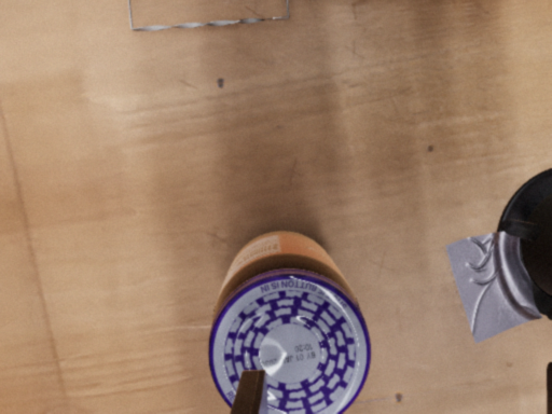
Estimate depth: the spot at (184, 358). About 33.3 centimeters.
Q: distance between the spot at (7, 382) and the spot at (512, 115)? About 38.0 centimeters.
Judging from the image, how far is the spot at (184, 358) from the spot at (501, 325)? About 21.5 centimeters.
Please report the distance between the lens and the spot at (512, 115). About 32.5 centimeters.
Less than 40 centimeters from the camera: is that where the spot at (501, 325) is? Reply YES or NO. YES.
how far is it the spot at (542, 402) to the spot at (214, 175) About 27.2 centimeters.
